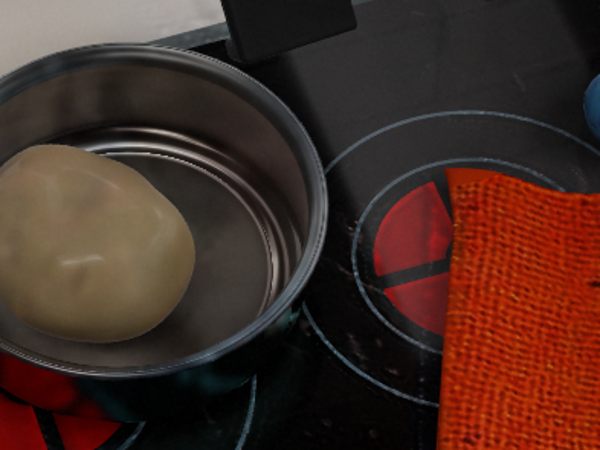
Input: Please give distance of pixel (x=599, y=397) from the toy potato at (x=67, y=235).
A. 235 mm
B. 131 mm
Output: B.
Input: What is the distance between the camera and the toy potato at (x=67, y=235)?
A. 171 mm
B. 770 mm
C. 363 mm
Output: B.
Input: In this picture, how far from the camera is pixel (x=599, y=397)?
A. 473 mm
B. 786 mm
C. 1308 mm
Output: B.
